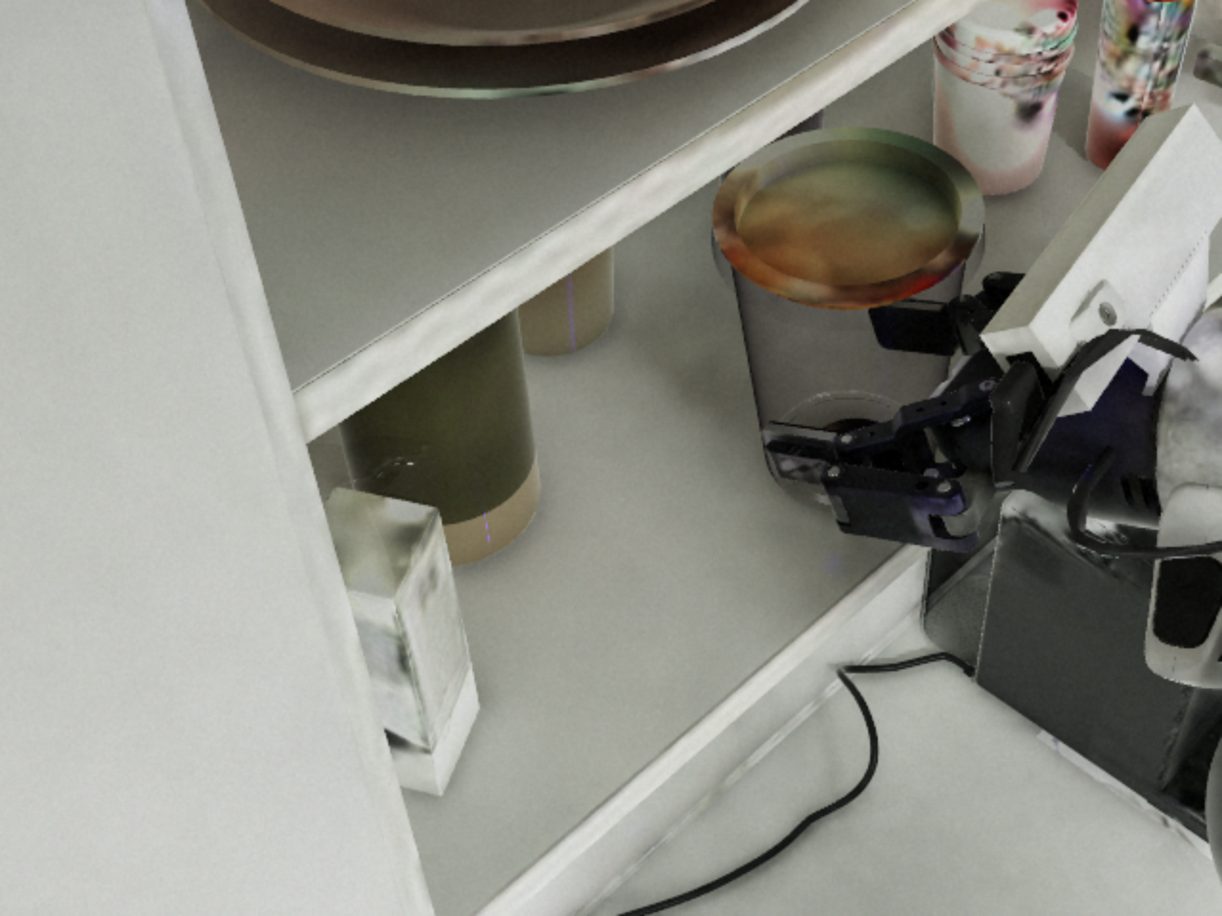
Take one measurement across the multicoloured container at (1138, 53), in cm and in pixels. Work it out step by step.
True span ≈ 4.0 cm
Opposite edges: (1098, 49), (1183, 59)
Span in pixels = √((1183 − 1098)² + (59 − 49)²) = 86 px
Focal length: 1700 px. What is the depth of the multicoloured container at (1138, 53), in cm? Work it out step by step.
Depth = focal length × true span ÷ span in pixels = 1700 × 4.0 ÷ 86 = 79.1 cm
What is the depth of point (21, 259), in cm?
29.1
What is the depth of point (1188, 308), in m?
0.574
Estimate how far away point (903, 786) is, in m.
1.380
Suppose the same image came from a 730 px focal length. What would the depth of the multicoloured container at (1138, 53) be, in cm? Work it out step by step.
Depth = focal length × true span ÷ span in pixels = 730 × 4.0 ÷ 86 = 34.0 cm
